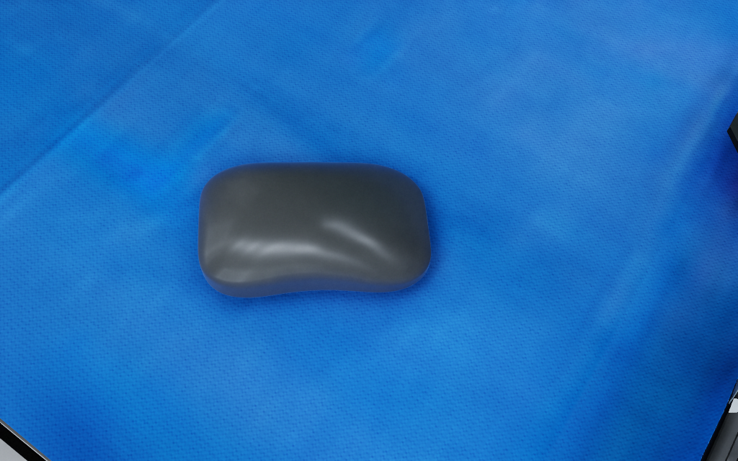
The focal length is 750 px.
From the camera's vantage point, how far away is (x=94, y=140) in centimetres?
38.1

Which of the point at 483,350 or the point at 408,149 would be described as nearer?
the point at 483,350

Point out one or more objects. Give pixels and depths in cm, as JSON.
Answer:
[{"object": "mouse", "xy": [290, 252], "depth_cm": 31.8}]

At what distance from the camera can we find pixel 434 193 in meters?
0.372

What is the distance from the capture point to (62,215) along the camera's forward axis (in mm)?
360

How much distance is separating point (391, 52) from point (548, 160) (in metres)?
0.106

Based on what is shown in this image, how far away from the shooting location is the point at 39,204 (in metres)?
0.362

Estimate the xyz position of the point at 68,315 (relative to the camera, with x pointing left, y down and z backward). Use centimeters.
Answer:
(13.4, 3.8, -33.5)

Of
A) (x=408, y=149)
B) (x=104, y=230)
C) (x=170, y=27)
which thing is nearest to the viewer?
(x=104, y=230)

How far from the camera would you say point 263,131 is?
38.7 cm

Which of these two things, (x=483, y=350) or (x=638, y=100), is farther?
(x=638, y=100)

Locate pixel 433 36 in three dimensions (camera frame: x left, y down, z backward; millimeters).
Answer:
(-36, -109, -422)

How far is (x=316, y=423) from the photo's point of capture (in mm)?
316

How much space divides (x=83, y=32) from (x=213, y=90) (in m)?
0.085

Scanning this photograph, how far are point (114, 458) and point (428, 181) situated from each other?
0.627 feet

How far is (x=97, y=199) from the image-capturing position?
1.196 feet

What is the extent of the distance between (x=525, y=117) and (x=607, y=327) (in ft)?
0.397

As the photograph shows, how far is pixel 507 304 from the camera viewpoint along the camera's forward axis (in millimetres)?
345
